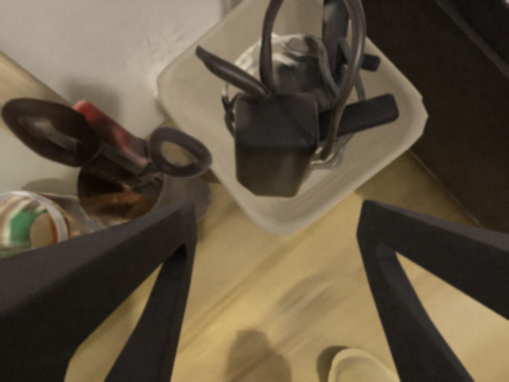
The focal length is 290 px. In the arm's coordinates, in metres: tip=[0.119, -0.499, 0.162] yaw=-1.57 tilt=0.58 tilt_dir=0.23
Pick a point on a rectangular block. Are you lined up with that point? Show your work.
Rectangular block: at (285, 146)
Spot straight below the gripper: (286, 213)
Offset right in the picture ≈ 0.001 m
Offset up in the picture ≈ 0.033 m
Picture right, in the arm's axes = (cos(yaw), sin(yaw)) = (cos(-1.57), sin(-1.57)) = (0.001, -1.000)
Picture up, in the arm's axes = (-sin(yaw), cos(yaw)) = (1.000, 0.001)
Move = offset right * picture right + offset up * picture up = 0.001 * (0.001, -1.000) + 0.033 * (1.000, 0.001) = (0.033, -0.001) m
Goal = tip + move = (0.119, -0.499) + (0.033, -0.001) = (0.152, -0.500) m
Length of the move = sqrt(0.033^2 + (-0.001)^2) = 0.033 m
Lined up (within 0.02 m)? 0.033 >= 0.02, so no
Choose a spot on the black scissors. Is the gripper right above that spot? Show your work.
Black scissors: at (46, 146)
Spot straight below the gripper: (286, 213)
Offset right in the picture ≈ -0.120 m
Offset up in the picture ≈ 0.034 m
Picture right, in the arm's axes = (cos(yaw), sin(yaw)) = (cos(-1.57), sin(-1.57)) = (0.001, -1.000)
Picture up, in the arm's axes = (-sin(yaw), cos(yaw)) = (1.000, 0.001)
Move = offset right * picture right + offset up * picture up = -0.120 * (0.001, -1.000) + 0.034 * (1.000, 0.001) = (0.034, 0.120) m
Goal = tip + move = (0.119, -0.499) + (0.034, 0.120) = (0.153, -0.379) m
Length of the move = sqrt(0.034^2 + 0.120^2) = 0.125 m
Lined up (within 0.02 m)? 0.125 >= 0.02, so no
